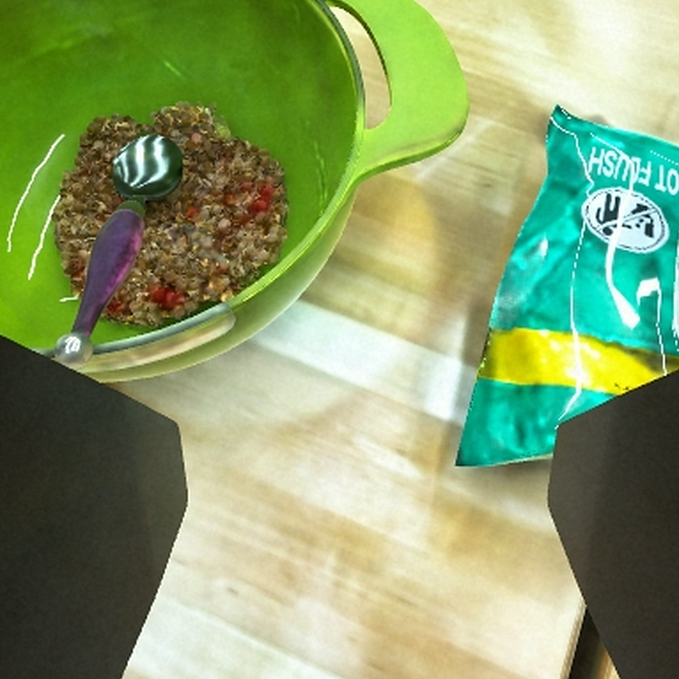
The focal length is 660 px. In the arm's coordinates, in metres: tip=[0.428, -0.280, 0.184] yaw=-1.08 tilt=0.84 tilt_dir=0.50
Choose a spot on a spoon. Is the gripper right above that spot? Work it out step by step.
Spoon: pixel (114, 261)
Where the gripper would land: (366, 557)
Error right in the image: about -0.085 m
Error up in the image: about 0.089 m
Image right, in the arm's axes = (cos(yaw), sin(yaw)) = (cos(-1.08), sin(-1.08)) = (0.471, -0.882)
Image up, in the arm's axes = (-sin(yaw), cos(yaw)) = (0.882, 0.471)
Move = error right * image right + error up * image up = -0.085 * (0.471, -0.882) + 0.089 * (0.882, 0.471) = (0.038, 0.117) m
New position = tip + move = (0.428, -0.280) + (0.038, 0.117) = (0.466, -0.163) m
Length of the move = sqrt(0.038^2 + 0.117^2) = 0.123 m
Lined up (within 0.02 m)? 0.123 >= 0.02, so no
